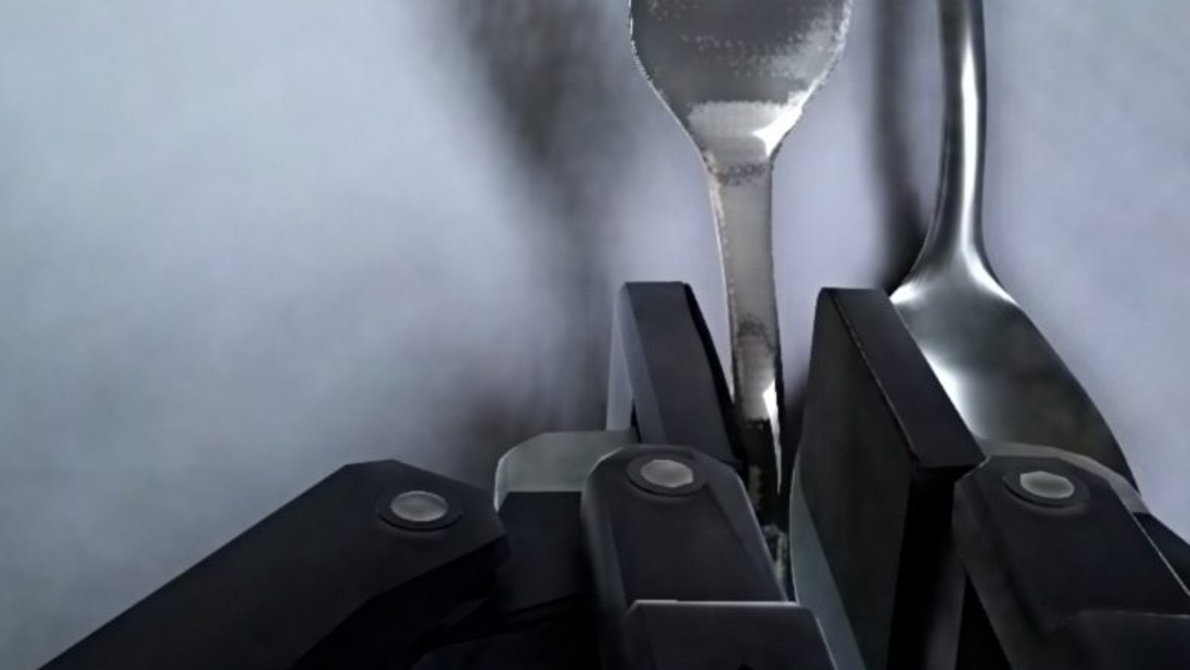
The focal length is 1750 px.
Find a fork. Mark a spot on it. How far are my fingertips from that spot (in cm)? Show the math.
Where the fingertips would meet: pixel (742, 375), depth ≈ 17.2 cm
Fork: pixel (784, 15), depth ≈ 17.5 cm
Forward = object depth - fingertip depth = 17.5 - 17.2 = 0.3 cm
Right of the fingertips ≈ 0.5 cm
Down from the fingertips ≈ -3.6 cm
Straight-line distance = √(forward² + right² + down²) = √(0.3² + 0.5² + (-3.6)²) = 3.6 cm
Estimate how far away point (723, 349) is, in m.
0.20
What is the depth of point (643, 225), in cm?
20.6
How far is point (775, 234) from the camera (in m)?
0.21
